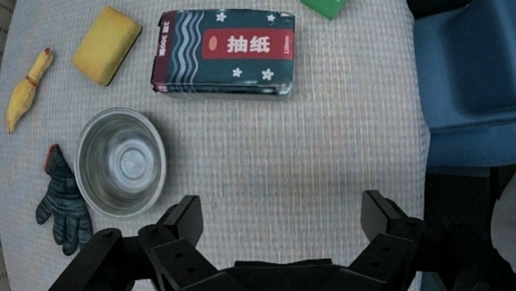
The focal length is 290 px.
How much do I need to move up or down, in my own frame, to center the gripper on the yellow sponge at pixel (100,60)? 105 mm up
Do you need to move left to be aligned with the yellow sponge? (yes/no) yes
Which way is the steel bowl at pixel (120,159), left or right of the gripper jaws? left
